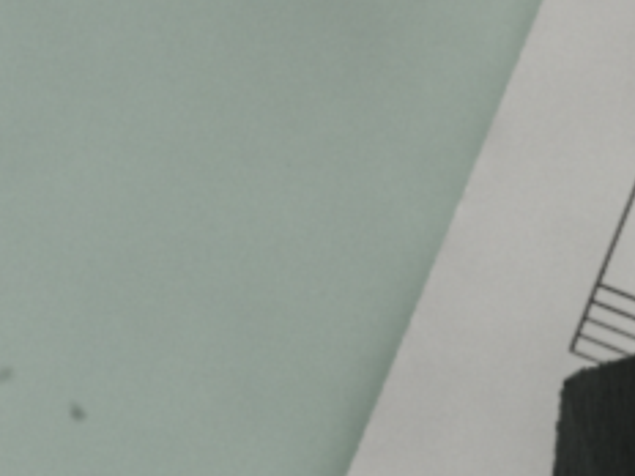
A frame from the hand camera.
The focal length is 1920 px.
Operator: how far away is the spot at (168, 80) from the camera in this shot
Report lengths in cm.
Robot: Depth: 19.3 centimetres.
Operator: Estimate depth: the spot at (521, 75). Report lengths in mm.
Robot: It's about 190 millimetres away.
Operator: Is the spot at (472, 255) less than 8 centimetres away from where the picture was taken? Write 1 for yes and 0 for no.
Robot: 0
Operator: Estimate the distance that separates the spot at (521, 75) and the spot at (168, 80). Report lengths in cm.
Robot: Roughly 3.5 centimetres in a straight line.
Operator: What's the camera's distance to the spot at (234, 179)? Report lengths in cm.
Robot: It's about 19.1 centimetres away.
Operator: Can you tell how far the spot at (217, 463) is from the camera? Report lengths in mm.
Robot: About 186 millimetres from the camera.
